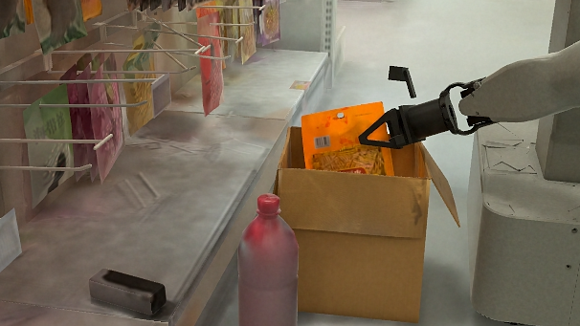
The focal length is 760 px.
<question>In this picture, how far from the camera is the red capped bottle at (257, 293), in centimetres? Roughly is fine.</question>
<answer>108 cm.</answer>
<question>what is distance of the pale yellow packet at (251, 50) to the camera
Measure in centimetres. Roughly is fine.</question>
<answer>216 cm.</answer>
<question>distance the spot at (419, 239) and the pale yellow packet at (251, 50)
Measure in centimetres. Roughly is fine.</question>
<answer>107 cm.</answer>
